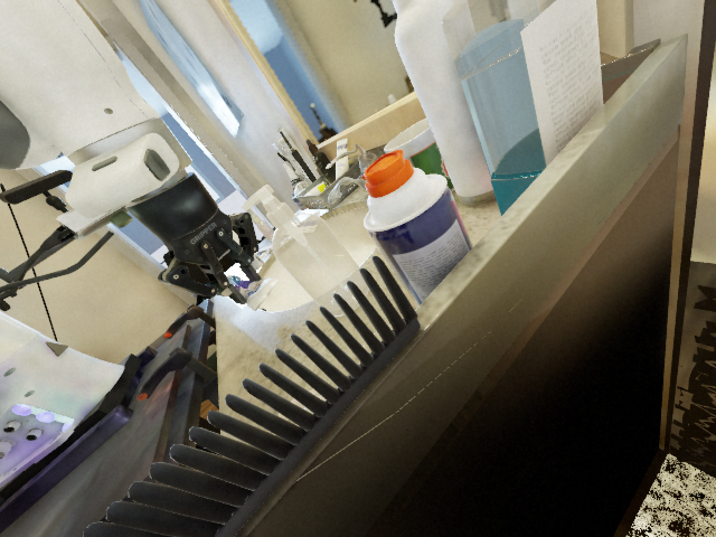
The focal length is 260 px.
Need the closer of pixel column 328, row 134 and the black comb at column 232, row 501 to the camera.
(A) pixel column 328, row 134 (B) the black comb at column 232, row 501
(B) the black comb at column 232, row 501
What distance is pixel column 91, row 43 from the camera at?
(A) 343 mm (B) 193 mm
(B) 193 mm
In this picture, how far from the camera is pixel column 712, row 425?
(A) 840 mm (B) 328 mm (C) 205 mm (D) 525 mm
(D) 525 mm
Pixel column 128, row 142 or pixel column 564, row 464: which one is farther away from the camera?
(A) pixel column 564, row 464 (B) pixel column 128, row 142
(A) pixel column 564, row 464
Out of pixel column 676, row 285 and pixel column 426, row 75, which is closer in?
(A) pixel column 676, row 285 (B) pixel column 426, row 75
(B) pixel column 426, row 75
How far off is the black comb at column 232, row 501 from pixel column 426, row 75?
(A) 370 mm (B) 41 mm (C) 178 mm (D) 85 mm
(A) 370 mm
